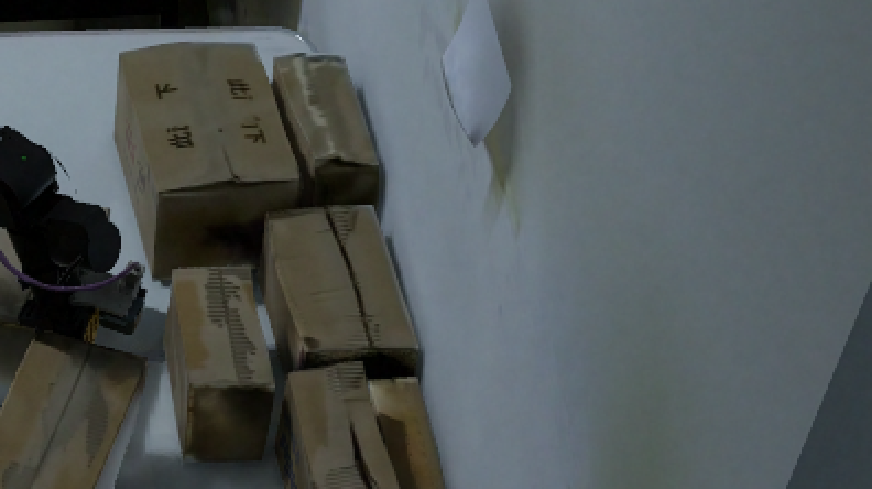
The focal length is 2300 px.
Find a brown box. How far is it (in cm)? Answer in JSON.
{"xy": [353, 294], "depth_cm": 279.6}
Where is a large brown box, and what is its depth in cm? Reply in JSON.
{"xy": [201, 170], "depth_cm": 284.1}
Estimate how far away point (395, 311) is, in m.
2.78
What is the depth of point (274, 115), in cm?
292.8
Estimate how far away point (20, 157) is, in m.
2.48
